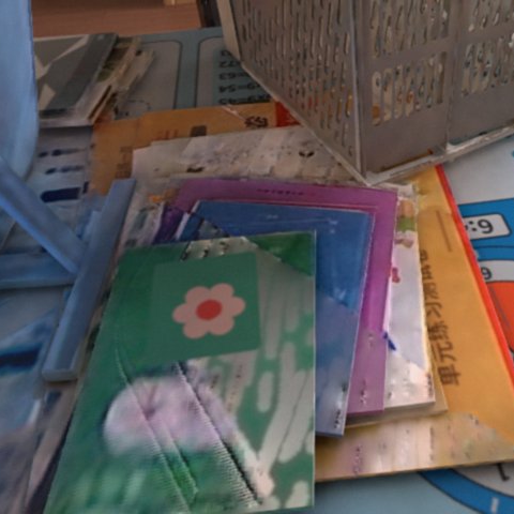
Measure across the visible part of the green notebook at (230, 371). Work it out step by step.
Physical size ≈ 12.9 cm
Opposite edges: (86, 371), (314, 371)
Size in pixels = 314 − 86 = 228 px
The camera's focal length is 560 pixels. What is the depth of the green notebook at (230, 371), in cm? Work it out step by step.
Distance from the camera = focal length × physical size ÷ size in pixels = 560 × 12.9 ÷ 228 = 31.7 cm
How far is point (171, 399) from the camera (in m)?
0.301
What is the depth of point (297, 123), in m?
0.511
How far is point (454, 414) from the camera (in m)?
0.308
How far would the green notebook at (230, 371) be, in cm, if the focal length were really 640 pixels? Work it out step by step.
Distance from the camera = focal length × physical size ÷ size in pixels = 640 × 12.9 ÷ 228 = 36.2 cm
